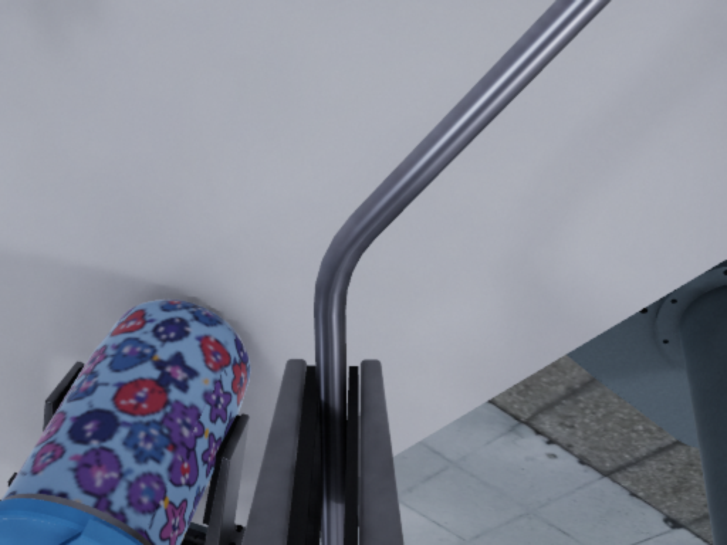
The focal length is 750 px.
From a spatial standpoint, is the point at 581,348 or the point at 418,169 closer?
the point at 418,169

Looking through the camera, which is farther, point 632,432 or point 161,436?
point 632,432

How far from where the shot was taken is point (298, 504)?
121 mm

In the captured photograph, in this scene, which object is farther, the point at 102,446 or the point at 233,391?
the point at 233,391

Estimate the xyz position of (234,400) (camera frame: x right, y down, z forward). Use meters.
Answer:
(-0.061, 0.061, 0.361)

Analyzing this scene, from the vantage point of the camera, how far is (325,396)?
145 mm

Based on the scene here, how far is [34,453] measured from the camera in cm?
31.1

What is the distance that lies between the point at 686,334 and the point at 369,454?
1.088 m

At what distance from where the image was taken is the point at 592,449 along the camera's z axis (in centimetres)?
196.5

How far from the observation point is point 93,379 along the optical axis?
0.332m

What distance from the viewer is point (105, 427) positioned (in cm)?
31.0

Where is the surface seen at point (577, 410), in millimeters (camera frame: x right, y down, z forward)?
(533, 345, 1880)

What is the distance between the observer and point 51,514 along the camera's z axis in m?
0.278

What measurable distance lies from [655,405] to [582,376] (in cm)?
50.0

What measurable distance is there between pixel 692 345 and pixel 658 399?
0.238 meters

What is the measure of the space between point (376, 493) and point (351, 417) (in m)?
0.020

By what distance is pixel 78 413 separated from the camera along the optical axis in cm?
31.7
